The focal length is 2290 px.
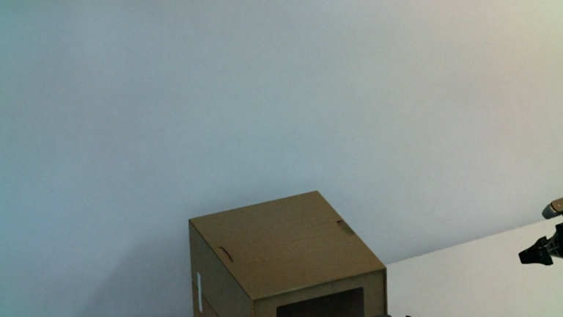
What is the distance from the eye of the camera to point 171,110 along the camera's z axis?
4.522 meters

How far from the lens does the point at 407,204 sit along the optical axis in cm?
489.3

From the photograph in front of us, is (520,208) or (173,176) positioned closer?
(173,176)

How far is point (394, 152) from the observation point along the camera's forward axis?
4819 millimetres

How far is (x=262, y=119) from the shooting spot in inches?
182.30

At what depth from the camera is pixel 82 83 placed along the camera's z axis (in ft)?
14.450

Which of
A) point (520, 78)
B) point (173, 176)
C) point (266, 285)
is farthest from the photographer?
point (520, 78)

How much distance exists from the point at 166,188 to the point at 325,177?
365 millimetres

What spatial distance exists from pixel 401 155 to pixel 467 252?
0.939 feet

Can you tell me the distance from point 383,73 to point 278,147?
0.270 metres

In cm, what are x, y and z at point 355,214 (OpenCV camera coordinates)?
(15.6, 11.9, 484.0)

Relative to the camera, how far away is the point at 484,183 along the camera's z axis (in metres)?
4.966

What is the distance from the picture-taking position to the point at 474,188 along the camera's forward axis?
495.9 centimetres

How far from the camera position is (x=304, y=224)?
4.510 metres

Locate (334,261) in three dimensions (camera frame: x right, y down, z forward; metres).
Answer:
(0.102, 0.197, 4.378)

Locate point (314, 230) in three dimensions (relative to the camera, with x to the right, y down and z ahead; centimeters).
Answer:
(6.5, 14.2, 448.6)

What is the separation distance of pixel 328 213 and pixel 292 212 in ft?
0.230

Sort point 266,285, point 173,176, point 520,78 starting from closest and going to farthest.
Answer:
point 266,285 → point 173,176 → point 520,78

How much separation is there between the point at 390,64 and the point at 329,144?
0.209 meters

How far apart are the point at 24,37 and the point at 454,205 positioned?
1.124 metres

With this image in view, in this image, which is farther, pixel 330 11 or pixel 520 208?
pixel 520 208

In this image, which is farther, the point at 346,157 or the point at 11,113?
the point at 346,157

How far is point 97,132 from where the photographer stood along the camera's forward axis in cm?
446.5
